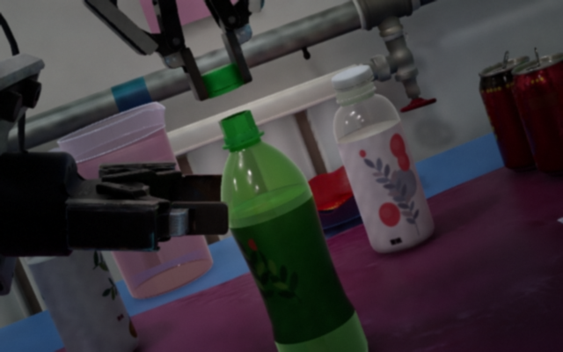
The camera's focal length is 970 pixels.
1. Distance of the green drink bottle located at [253, 170] from the lens? [cm] Tell me briefly.
Close to 67.3 centimeters.
2. Distance of the red valve handle located at [415, 102] from the lens? [cm] Tell me briefly.
Close to 129.4 centimeters.
3. Distance of the white cap bottle located at [398, 201] from the lens? [cm] Tell me briefly.
Close to 91.8 centimeters.
4. Distance of the point at [485, 84] from the lens? [cm] Tell me briefly.
Close to 102.6 centimeters.
5. Distance of the point at [291, 71] from the lens? [cm] Tell me briefly.
Close to 133.4 centimeters.
6. Distance of the point at [12, 300] from the lens? [cm] Tell me briefly.
Close to 127.4 centimeters.
7. Camera distance of the point at [68, 174]? [cm] Tell me briefly.
Close to 67.9 centimeters.
